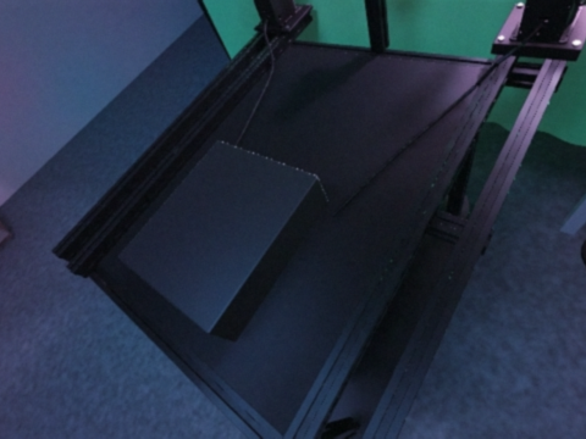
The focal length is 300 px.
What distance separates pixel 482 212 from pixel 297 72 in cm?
52.7

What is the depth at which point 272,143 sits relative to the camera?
62.2cm

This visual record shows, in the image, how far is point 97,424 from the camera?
1221 mm

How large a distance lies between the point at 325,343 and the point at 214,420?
3.019 feet

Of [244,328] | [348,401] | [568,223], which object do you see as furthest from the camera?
[568,223]

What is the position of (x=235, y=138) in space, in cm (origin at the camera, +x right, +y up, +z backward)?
(-12.4, 17.6, -67.0)

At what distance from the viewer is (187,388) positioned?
116.7 centimetres

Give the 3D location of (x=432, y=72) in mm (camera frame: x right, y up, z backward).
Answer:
(269, 283, -570)

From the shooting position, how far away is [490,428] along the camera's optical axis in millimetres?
808

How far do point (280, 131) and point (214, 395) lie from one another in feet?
1.571

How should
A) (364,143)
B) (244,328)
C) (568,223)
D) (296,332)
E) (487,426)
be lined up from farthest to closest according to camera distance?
(568,223)
(487,426)
(364,143)
(244,328)
(296,332)

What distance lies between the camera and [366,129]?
55.4 centimetres

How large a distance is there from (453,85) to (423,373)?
1.599 ft

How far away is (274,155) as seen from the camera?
0.603 metres

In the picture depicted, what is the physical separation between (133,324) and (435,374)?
4.057ft

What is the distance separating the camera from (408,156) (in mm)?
495

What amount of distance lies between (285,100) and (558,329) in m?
1.016

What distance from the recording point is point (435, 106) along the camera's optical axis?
52.7 centimetres

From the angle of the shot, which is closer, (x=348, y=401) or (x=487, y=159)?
(x=348, y=401)

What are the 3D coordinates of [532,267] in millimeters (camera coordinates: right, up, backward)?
(793, -159, -957)

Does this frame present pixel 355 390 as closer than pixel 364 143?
No

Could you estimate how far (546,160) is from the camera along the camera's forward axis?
111.3 cm

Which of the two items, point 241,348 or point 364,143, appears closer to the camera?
point 241,348
